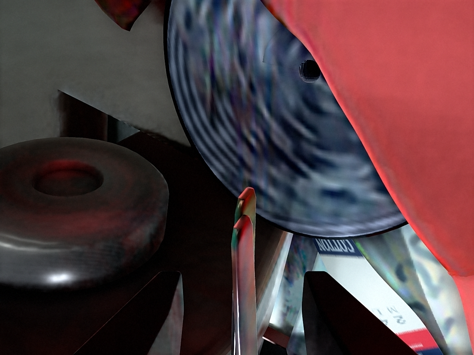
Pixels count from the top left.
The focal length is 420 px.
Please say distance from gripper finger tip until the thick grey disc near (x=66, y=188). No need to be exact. 3 in from the fingertips.
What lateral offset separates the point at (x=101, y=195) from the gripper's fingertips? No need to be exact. About 2 in to the left, I think.
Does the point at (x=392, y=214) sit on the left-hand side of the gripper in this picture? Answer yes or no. No.
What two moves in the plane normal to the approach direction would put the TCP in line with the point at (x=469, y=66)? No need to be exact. 2 in to the right and 2 in up, then it's aligned.
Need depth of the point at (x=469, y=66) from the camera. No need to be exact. Close to 4 in.
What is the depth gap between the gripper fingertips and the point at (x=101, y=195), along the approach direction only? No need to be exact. Looks like 2 in.
